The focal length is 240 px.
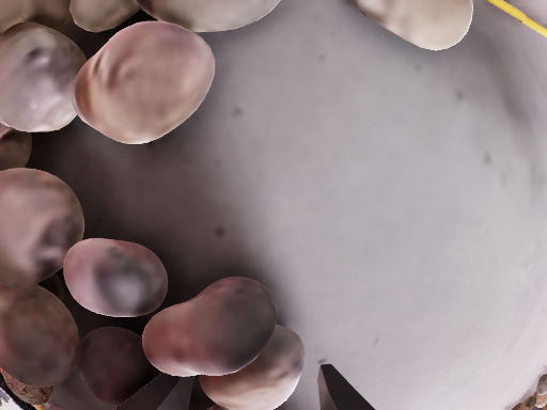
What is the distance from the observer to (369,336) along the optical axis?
8.5cm

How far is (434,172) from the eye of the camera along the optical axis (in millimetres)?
72

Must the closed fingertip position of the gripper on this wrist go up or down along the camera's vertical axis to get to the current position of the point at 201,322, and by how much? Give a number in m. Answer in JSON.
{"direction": "up", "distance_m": 0.037}

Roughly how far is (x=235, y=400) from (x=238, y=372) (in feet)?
0.044

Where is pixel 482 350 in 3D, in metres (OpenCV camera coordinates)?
(0.133, 0.093, 0.093)

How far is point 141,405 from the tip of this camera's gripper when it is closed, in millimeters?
43

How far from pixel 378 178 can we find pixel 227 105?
5.3cm

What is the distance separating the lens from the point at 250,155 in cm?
7.1

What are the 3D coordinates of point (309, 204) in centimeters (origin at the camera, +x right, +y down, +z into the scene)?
(1.1, 0.0, 7.4)

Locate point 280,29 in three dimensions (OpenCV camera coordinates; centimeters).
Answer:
(0.2, -5.6, 6.3)

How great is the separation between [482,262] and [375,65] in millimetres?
95

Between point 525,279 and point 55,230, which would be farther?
point 525,279

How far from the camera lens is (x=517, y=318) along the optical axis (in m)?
0.089

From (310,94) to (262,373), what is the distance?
86mm

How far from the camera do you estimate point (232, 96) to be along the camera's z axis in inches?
2.65

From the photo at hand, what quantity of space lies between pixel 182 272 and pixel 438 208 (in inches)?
3.75

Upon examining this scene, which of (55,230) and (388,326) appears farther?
(388,326)

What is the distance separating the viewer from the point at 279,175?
0.072m

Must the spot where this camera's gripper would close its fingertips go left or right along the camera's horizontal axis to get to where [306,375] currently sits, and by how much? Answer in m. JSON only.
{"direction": "right", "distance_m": 0.022}

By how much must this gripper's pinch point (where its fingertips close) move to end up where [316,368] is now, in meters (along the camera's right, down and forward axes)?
(0.026, 0.010, 0.015)

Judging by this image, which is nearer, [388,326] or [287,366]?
[287,366]

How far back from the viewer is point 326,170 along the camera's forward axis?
0.236 ft

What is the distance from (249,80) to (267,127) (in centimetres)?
1.6

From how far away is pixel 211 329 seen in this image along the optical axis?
45 millimetres

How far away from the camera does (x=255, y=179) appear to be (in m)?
0.073
